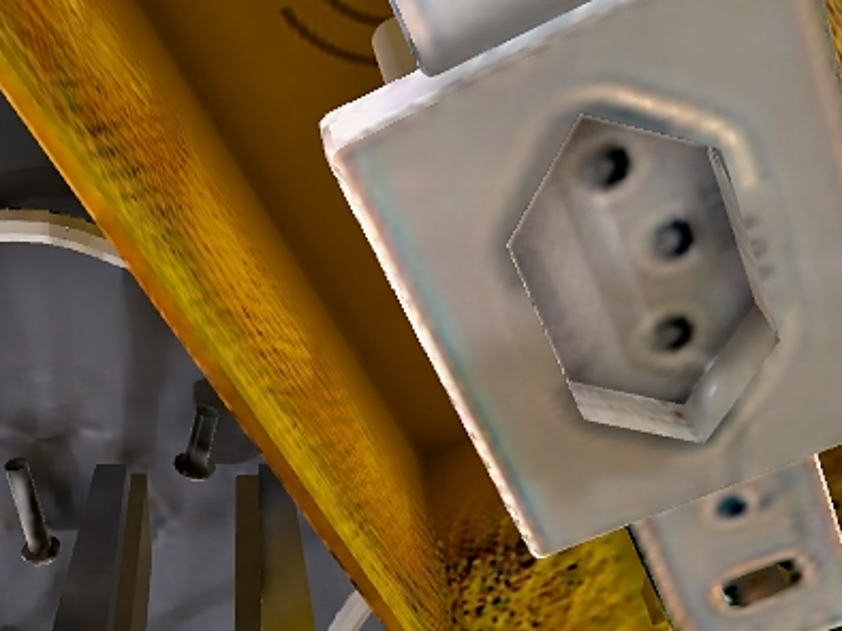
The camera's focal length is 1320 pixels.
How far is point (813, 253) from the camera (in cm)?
10.8
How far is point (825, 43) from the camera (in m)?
0.10
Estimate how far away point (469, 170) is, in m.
0.10
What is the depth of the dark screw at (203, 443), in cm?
18.1
